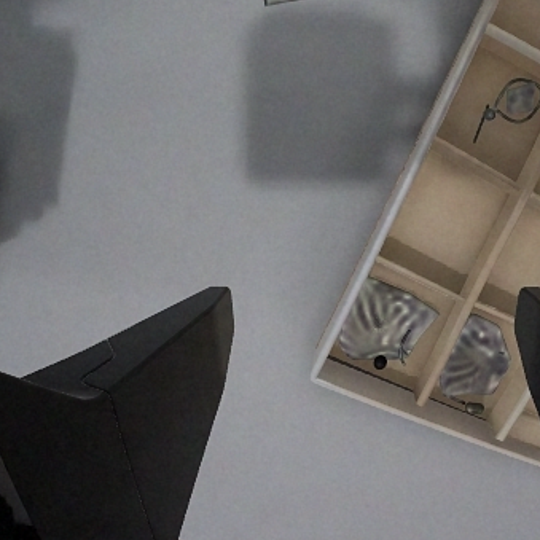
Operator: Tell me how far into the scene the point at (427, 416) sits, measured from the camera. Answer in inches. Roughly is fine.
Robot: About 8 inches.
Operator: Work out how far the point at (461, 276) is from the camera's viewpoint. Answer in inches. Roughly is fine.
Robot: About 9 inches.
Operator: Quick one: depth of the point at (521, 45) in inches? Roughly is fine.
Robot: About 7 inches.
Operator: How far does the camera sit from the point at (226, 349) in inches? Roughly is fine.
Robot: About 4 inches.
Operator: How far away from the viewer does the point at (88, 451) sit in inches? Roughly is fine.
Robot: About 2 inches.
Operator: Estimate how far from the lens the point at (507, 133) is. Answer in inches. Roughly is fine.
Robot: About 8 inches.
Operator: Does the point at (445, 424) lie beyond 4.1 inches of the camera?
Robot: Yes.
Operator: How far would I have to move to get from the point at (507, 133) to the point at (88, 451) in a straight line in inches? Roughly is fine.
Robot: About 8 inches.
